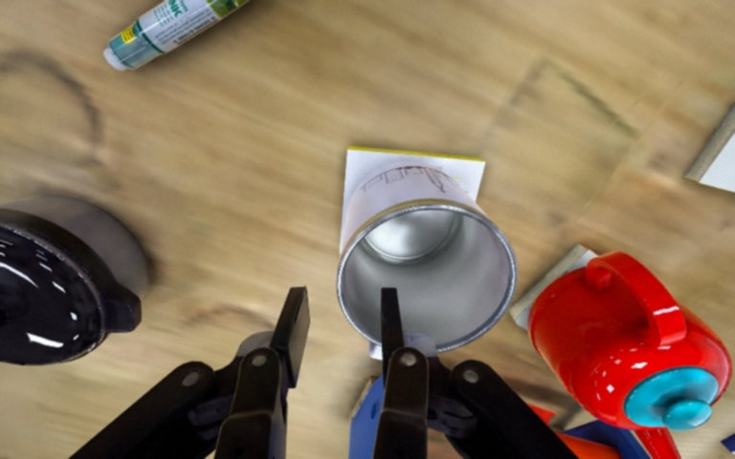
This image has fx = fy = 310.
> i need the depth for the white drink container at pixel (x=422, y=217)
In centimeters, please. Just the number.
23.1
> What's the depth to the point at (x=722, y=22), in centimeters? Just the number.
19.7
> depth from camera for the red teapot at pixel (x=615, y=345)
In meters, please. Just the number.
0.200
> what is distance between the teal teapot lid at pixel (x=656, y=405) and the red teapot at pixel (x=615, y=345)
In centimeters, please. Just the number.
4.6
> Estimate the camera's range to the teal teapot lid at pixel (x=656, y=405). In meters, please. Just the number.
0.199
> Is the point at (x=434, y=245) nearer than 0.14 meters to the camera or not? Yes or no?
No.
